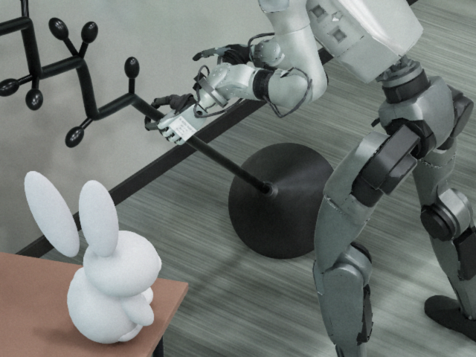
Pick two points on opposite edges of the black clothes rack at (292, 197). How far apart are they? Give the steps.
Actual span ≈ 23.5 cm
Edges: (251, 249), (260, 149)
Span in pixels = √((260 − 251)² + (249 − 149)²) = 100 px
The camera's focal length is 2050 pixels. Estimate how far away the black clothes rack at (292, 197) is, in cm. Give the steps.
Distance = focal length × actual span ÷ span in pixels = 2050 × 23.5 ÷ 100 = 481.8 cm
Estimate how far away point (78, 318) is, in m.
3.221
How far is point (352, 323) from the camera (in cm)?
413.4
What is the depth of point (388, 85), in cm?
389.4
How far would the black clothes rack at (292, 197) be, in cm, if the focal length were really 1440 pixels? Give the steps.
Distance = focal length × actual span ÷ span in pixels = 1440 × 23.5 ÷ 100 = 338.4 cm
